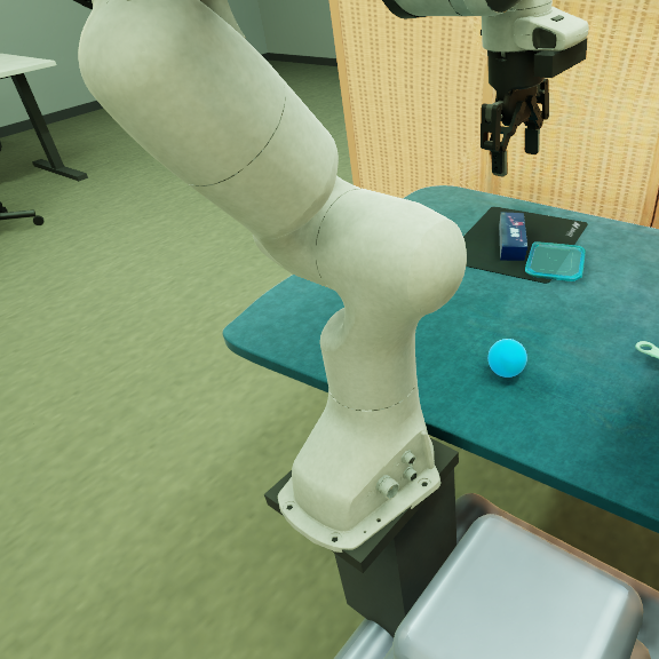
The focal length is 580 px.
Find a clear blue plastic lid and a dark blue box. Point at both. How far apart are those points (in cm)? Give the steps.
Clear blue plastic lid: at (573, 262), depth ≈ 120.3 cm
Dark blue box: at (516, 232), depth ≈ 126.2 cm
Difference in the image plane ≈ 13.1 cm
Depth difference = 126.2 − 120.3 = 5.9 cm
Distance = √(difference in the image plane² + depth difference²) = √(13.1² + 5.9²) = 14.4 cm
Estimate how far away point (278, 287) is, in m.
1.21
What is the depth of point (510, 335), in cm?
102.5
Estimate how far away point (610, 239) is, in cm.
128.3
